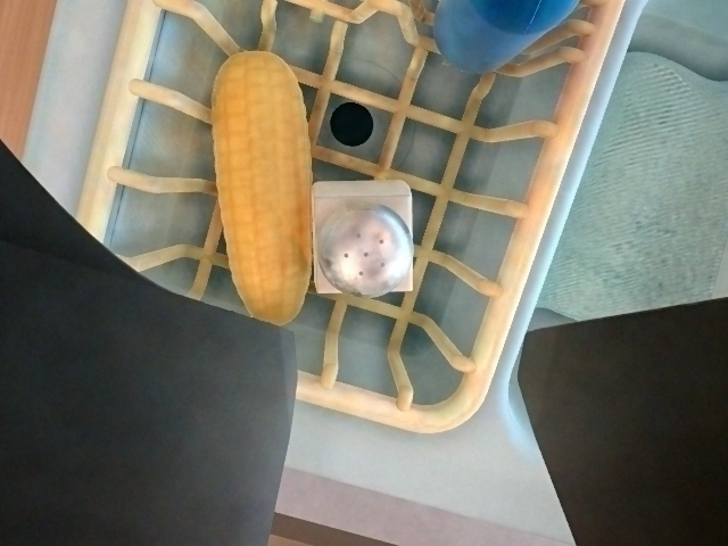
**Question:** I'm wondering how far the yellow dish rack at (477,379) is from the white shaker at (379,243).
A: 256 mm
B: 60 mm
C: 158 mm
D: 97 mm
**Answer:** B

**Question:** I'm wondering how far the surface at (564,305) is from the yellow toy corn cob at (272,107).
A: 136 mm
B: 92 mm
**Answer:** A

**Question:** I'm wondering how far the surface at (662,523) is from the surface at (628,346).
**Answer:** 19 mm

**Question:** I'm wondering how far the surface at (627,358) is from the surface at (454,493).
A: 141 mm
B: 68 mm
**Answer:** A

